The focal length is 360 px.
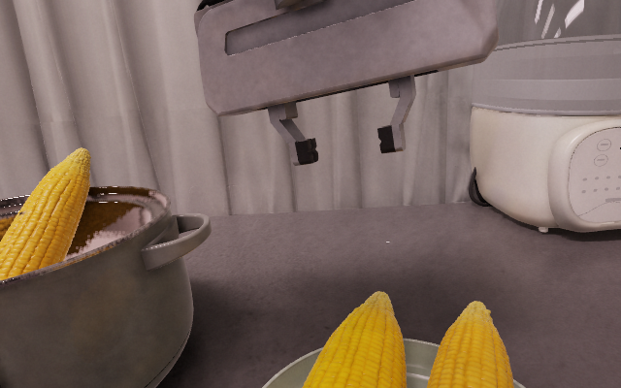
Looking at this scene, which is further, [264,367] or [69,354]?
[264,367]

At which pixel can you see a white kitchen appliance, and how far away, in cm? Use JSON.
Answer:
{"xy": [559, 161], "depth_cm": 47.7}

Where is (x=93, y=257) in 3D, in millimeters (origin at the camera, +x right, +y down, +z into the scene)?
(-133, 39, 221)

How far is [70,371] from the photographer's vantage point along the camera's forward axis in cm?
21.3

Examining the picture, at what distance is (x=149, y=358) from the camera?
10.12 inches

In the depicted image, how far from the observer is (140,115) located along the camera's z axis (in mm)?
675

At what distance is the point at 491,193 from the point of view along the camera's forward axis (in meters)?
0.61

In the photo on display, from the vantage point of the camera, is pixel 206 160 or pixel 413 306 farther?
pixel 206 160

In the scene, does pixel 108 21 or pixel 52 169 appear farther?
pixel 108 21

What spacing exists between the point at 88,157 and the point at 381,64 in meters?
0.33

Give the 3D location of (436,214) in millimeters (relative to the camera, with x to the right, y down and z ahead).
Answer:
(221, 37, 636)

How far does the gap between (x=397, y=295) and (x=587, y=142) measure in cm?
32.2

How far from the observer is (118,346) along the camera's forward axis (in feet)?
0.77

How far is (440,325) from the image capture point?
1.132 ft

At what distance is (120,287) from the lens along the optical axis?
0.24m

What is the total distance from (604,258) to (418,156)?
0.32m

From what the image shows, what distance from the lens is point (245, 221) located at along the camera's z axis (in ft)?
2.19

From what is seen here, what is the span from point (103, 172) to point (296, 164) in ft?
1.89
